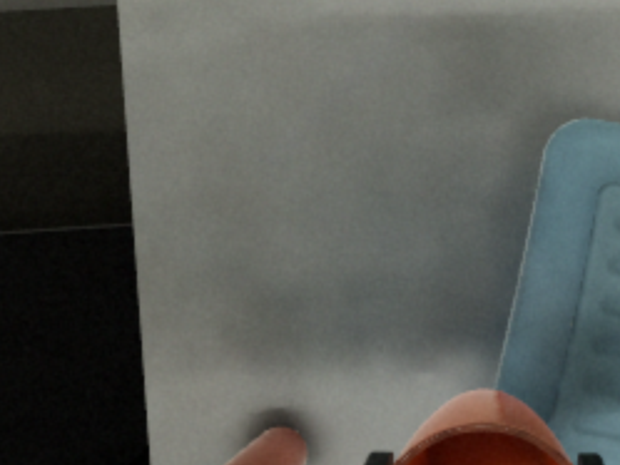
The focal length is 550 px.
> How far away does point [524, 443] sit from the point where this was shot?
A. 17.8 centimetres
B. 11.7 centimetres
A
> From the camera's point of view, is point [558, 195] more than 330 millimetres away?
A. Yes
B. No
B
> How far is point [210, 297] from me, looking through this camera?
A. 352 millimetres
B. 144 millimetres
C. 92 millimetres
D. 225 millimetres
A
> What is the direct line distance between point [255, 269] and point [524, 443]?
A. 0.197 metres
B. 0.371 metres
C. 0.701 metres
A
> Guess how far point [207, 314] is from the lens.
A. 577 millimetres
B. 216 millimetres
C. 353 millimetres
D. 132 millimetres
C
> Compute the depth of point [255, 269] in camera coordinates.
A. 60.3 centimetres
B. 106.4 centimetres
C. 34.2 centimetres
C
